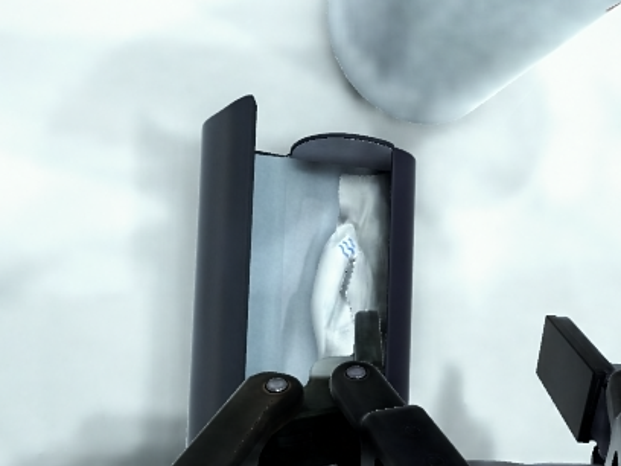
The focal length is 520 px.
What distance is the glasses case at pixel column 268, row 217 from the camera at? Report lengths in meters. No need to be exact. 0.23 m
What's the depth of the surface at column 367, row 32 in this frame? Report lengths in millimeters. 214 mm
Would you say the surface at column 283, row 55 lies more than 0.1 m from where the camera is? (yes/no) Yes
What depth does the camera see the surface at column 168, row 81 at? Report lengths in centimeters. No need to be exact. 23 cm
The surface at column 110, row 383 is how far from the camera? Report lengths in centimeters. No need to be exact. 20 cm
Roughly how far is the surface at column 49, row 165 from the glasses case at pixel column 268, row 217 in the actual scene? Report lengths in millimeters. 86 mm
